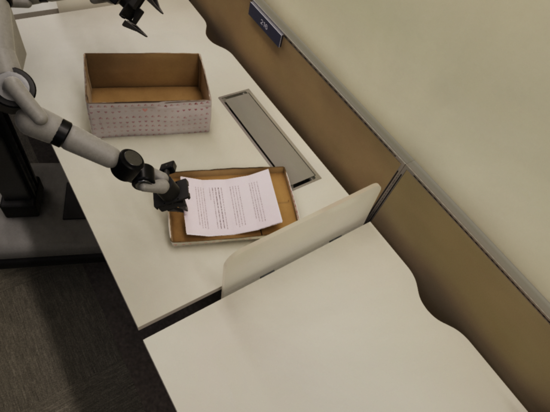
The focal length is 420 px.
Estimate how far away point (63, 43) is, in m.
1.639
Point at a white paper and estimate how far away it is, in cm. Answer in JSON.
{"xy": [221, 197], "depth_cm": 135.0}
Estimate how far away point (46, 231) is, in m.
1.759
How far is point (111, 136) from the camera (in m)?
1.415
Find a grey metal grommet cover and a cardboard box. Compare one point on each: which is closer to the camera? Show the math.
Grey metal grommet cover: at (283, 156), depth ≈ 151.4 cm
Cardboard box: at (157, 106), depth ≈ 136.3 cm
Depths: 136.3 < 151.4
Answer: cardboard box
